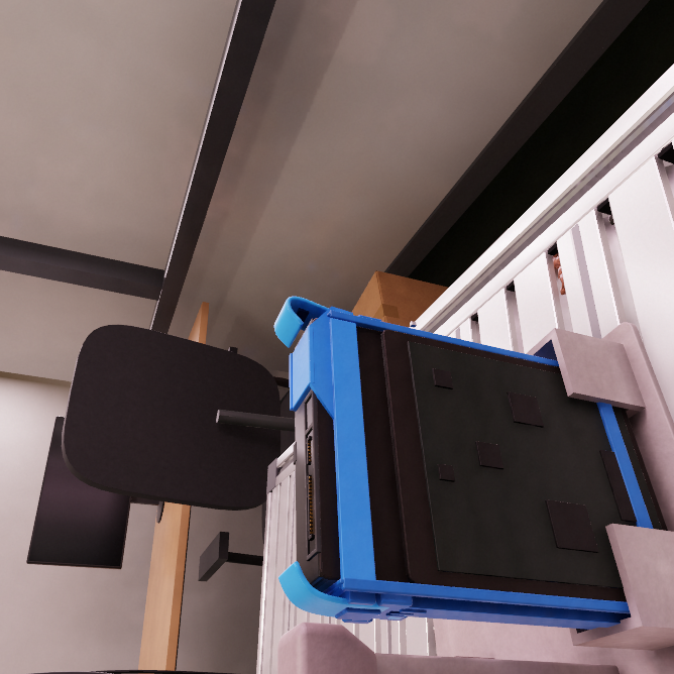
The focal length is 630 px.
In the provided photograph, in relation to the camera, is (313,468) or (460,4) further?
(460,4)

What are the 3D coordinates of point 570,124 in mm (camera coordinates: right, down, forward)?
(611, -552, 1711)

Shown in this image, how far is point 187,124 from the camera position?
5.991 feet

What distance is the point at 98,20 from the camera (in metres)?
1.549

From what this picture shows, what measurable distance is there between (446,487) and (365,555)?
4.2 cm

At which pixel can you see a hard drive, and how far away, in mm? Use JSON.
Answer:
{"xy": [390, 515], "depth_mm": 205}

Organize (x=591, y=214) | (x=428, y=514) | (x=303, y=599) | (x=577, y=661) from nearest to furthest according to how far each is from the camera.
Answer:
(x=303, y=599) < (x=428, y=514) < (x=577, y=661) < (x=591, y=214)

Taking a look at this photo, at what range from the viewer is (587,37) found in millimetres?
1608

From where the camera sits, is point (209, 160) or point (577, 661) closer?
point (577, 661)

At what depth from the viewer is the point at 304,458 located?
219 mm

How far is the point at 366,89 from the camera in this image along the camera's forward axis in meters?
1.738

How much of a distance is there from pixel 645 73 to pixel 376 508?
159.8cm

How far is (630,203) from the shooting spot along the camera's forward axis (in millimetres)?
322

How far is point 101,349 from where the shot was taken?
61.44 inches

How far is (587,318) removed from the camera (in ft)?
1.087

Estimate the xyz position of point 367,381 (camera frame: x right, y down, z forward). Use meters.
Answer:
(0.011, 0.017, 0.236)

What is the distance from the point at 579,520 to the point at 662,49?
5.075 feet
